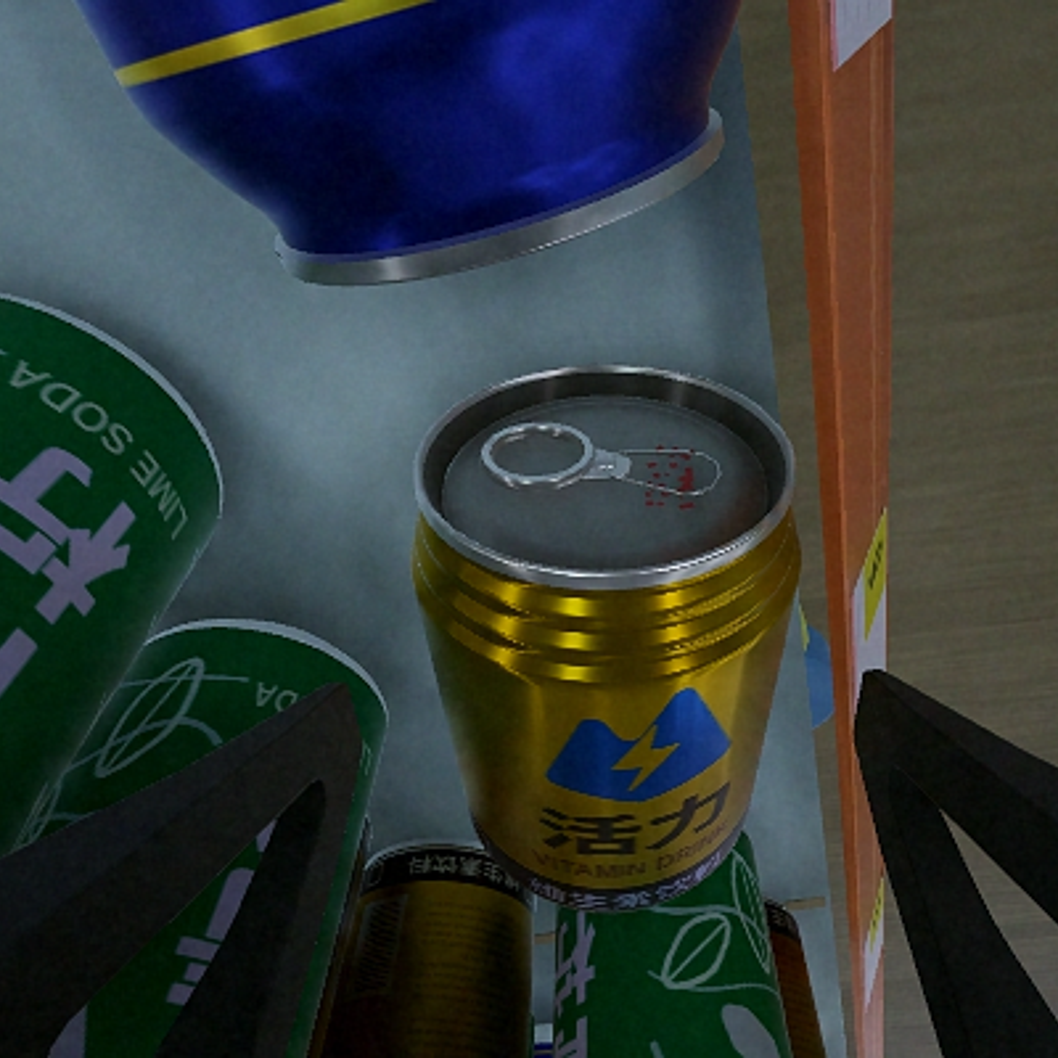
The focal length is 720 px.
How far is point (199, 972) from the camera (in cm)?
11.8
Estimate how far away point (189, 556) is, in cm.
13.4
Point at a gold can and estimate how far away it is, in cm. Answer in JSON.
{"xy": [593, 771], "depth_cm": 11.1}
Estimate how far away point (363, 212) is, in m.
0.07
